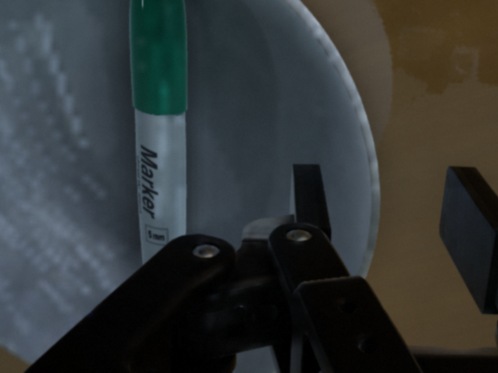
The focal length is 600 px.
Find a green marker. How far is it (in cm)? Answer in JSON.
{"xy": [170, 196], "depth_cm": 23.4}
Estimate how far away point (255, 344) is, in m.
0.120
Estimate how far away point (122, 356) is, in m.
0.088
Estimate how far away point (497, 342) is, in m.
0.131
